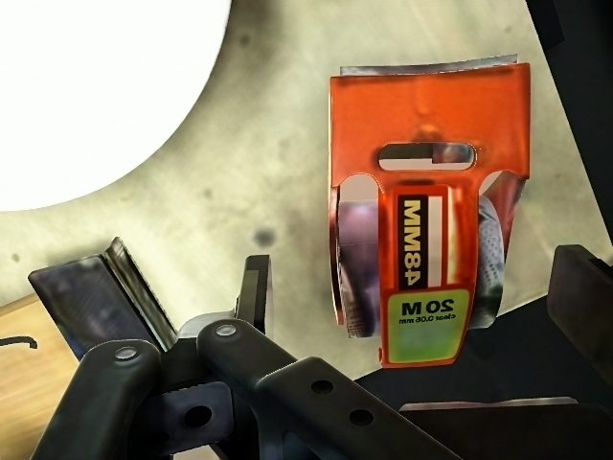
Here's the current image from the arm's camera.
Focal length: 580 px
How far is point <541, 57> displaced sideways from the gripper fingers? -> 5.7cm right
Tell me the horizontal and vertical moves to align the end effector with point <326, 321>. -> 1.9cm left / 5.4cm down
gripper axis vs point <244, 246>: inside 3cm? Reply YES or NO. -> NO
How far is point <541, 57> displaced vertically from the end effector's aim, in the end effector frame? -> 5.3cm up
